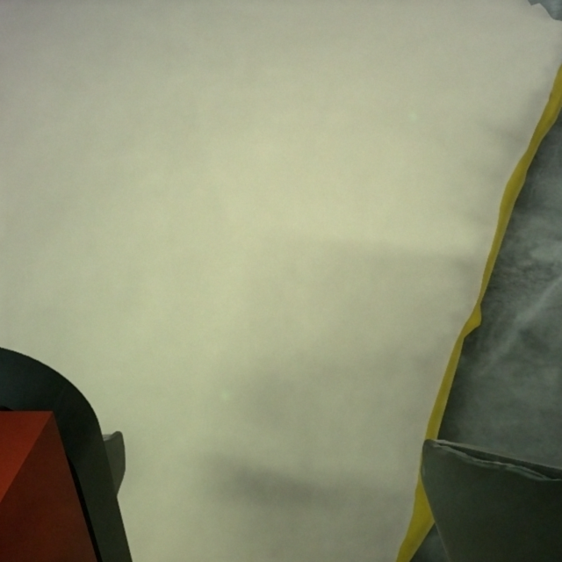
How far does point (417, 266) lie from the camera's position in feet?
0.710

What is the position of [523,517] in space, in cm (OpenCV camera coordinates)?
(4.2, 4.1, 8.4)

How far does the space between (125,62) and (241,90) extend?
0.067 meters

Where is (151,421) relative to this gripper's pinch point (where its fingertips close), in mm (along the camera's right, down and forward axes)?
(-49, 15, 62)

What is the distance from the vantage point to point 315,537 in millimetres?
190

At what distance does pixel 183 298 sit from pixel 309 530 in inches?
4.15

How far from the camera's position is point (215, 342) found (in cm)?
20.1

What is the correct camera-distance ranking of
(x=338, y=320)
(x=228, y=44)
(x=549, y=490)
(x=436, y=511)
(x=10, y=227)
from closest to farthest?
(x=549, y=490) → (x=436, y=511) → (x=338, y=320) → (x=10, y=227) → (x=228, y=44)

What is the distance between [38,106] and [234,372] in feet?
0.579

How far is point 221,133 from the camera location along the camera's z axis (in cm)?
22.8

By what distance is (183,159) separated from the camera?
0.738 ft

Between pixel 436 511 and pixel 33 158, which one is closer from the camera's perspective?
pixel 436 511

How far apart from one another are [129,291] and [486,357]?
19.1cm

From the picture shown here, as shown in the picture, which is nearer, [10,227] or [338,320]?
[338,320]

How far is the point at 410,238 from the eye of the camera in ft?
0.717

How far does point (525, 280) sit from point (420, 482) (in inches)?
5.32

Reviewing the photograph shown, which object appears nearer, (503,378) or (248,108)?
(248,108)

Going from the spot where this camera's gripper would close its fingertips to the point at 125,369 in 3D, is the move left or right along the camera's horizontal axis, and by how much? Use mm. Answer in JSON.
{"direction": "left", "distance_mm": 62}

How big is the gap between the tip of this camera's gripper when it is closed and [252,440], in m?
0.067

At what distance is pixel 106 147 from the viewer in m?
0.233

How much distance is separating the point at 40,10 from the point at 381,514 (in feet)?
1.088

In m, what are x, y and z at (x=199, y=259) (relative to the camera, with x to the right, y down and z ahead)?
(-0.035, -0.009, 0.209)

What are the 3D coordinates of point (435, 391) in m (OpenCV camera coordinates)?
(0.067, 0.048, 0.210)

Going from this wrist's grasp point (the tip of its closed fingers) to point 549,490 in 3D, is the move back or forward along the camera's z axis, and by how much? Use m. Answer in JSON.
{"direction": "back", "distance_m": 0.055}

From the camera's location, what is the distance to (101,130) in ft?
0.778

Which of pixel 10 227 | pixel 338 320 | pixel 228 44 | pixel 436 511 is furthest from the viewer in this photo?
pixel 228 44

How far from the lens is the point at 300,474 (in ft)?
0.634
